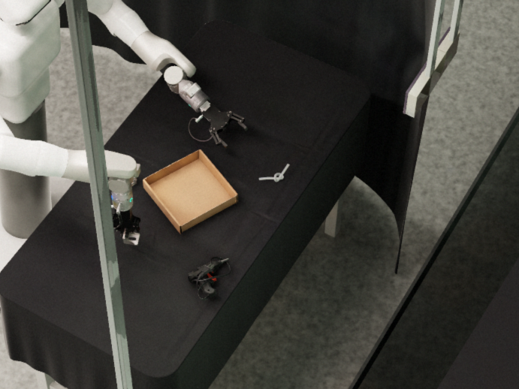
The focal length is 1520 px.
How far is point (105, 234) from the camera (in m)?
2.392
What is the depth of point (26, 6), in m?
4.039
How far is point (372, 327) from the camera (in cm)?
501.0
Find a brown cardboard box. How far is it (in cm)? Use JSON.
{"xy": [178, 194], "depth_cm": 444.5}
